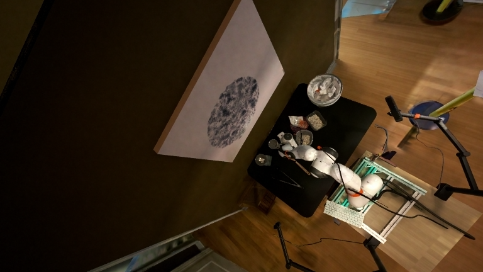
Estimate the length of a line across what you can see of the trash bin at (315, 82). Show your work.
True span ~ 29.4 cm
Edge pixels: (313, 78), (336, 101)
Span in the image = sqrt((336 - 313)**2 + (101 - 78)**2) = 33 px
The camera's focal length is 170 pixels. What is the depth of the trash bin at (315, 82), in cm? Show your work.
Distance from the camera = focal length * true span / span in the image = 170 * 29.4 / 33 = 151.5 cm
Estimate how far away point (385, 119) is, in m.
2.113
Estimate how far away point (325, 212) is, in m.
1.510
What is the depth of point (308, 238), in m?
2.241
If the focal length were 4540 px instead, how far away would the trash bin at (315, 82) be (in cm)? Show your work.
Distance from the camera = focal length * true span / span in the image = 4540 * 29.4 / 33 = 4044.7 cm
